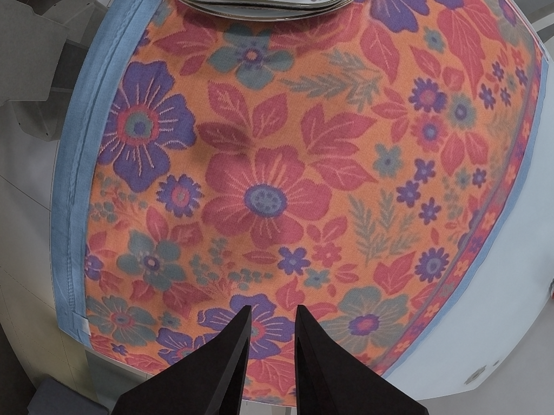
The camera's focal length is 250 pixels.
Q: If I drew a straight line from the spot at <470, 208> to the spot at <47, 88>, how long would it be? Report lengths in millimeters. Just the number.
A: 762
Q: Depth estimate for the spot at <336, 125>, please. Report lengths in millimeters. Just the number.
A: 207
Q: By how much does the camera's distance to the spot at <88, 340> exceed its distance to the spot at <279, 1>? Report lengths in millimeters. Just the number.
A: 146
